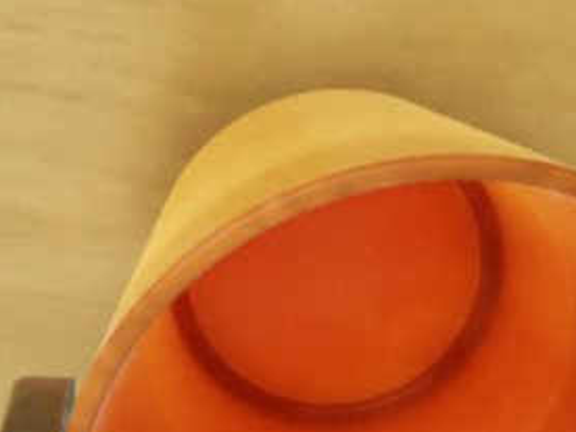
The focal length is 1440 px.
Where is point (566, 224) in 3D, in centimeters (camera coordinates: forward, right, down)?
(18.5, 3.5, 0.1)

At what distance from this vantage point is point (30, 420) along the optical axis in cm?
14.1

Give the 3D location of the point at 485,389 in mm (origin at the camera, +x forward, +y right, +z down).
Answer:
(218, 30, 26)

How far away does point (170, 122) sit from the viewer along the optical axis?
0.223 meters

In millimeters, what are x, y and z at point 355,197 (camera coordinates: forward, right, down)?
(219, 10, -3)

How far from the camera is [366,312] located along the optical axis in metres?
0.225

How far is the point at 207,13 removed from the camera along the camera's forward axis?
0.719 feet

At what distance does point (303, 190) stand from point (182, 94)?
9.2cm

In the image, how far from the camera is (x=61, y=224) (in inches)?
8.91

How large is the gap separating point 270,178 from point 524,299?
80mm

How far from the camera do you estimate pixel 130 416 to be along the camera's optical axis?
0.584ft

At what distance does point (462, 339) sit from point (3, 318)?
0.073m

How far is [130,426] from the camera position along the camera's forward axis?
0.177m

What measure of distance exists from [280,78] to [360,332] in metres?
0.042

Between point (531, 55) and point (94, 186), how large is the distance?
2.79 inches

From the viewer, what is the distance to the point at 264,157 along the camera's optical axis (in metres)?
0.161

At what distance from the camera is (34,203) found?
0.225 metres
